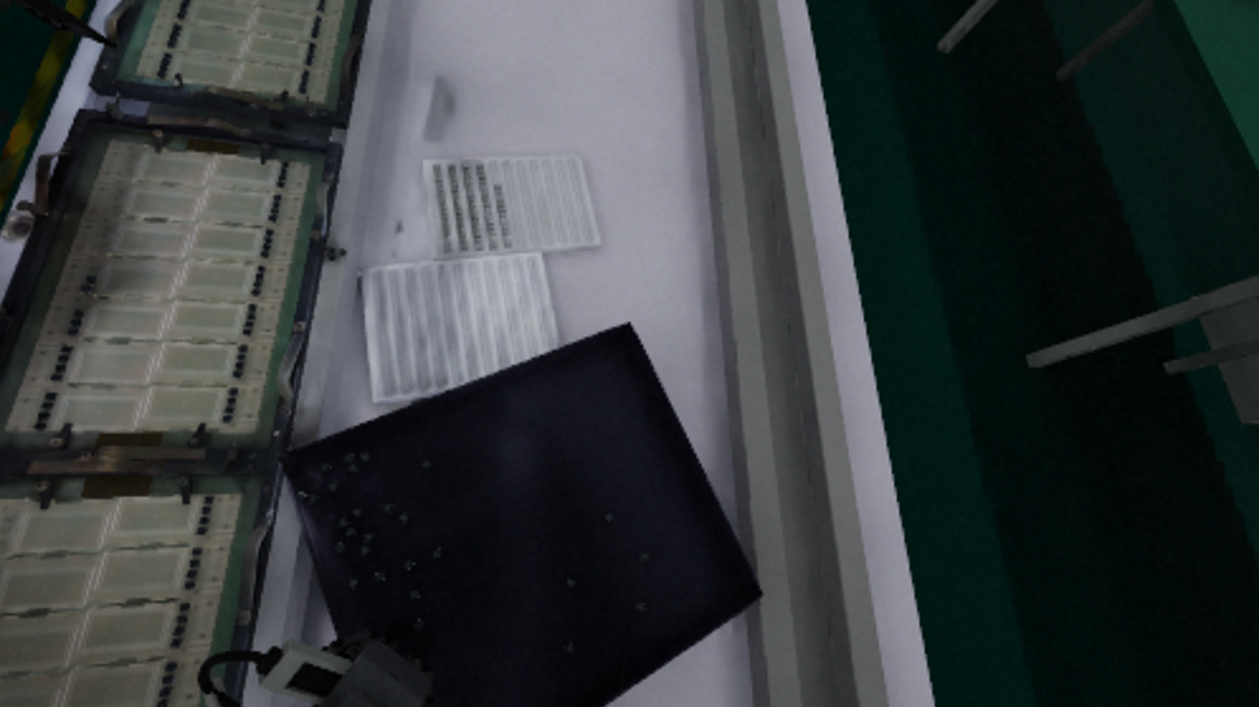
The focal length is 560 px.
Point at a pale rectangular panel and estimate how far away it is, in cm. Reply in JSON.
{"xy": [56, 343], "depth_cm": 52.1}
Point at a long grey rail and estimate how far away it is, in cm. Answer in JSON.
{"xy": [801, 639], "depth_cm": 67.7}
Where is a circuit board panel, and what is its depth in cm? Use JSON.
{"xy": [173, 29], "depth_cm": 65.2}
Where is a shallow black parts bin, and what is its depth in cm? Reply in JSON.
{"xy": [500, 470], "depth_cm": 58.4}
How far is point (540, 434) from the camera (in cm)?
60.8
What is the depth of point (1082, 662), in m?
1.534
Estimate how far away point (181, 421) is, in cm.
52.7
